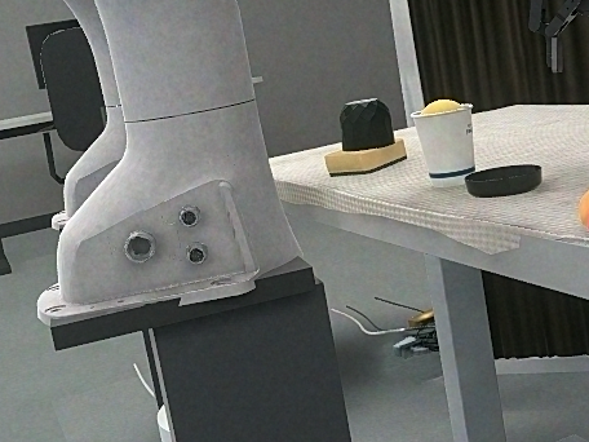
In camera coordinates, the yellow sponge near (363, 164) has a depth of 130.6 cm.
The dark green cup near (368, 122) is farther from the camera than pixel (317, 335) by 53.3 cm.
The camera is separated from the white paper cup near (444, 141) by 107.8 cm.
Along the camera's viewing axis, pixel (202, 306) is 74.5 cm out.
